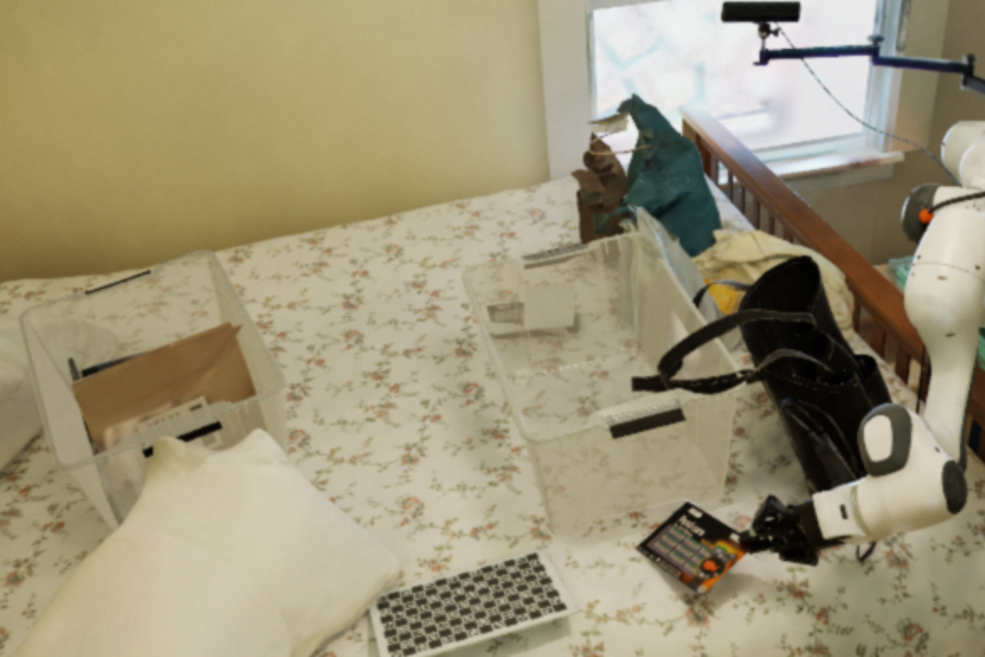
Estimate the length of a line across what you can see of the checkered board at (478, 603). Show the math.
Physical size ≈ 30.1 cm
Edges: (374, 634), (559, 580)
Size in the image = sqrt((559 - 374)^2 + (634 - 580)^2) = 193 px
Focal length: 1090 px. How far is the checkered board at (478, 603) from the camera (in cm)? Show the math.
Depth = focal length * physical size / size in the image = 1090 * 30.1 / 193 = 170.0 cm
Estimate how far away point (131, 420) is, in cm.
195.8
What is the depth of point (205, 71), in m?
2.69
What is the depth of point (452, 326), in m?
2.41
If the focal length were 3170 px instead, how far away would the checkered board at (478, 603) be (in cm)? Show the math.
Depth = focal length * physical size / size in the image = 3170 * 30.1 / 193 = 494.4 cm
